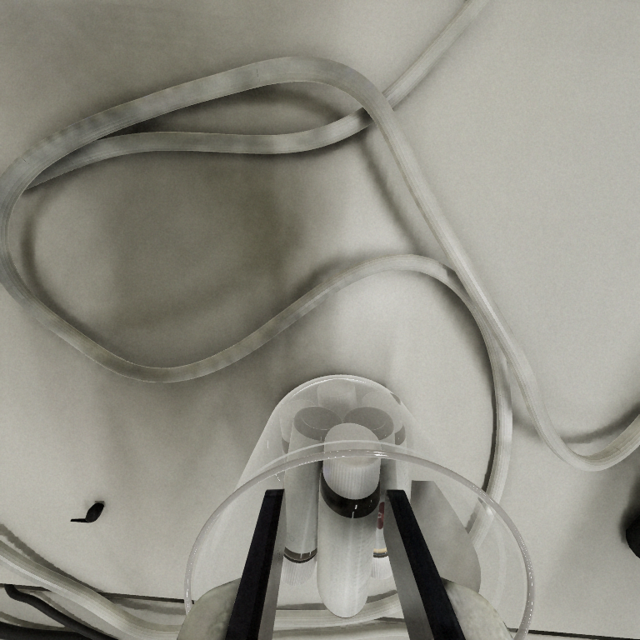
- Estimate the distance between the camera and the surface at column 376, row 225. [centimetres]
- 12.3 centimetres
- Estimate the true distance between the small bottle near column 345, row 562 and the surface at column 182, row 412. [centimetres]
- 12.1 centimetres
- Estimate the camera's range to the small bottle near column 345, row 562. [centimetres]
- 8.1 centimetres
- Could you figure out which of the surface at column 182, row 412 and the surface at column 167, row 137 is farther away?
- The surface at column 182, row 412
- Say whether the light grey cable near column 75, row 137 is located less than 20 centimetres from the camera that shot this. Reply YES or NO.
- YES
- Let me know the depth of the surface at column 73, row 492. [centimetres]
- 15.5 centimetres
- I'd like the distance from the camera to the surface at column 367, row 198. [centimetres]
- 12.1 centimetres
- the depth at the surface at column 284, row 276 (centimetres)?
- 12.8 centimetres
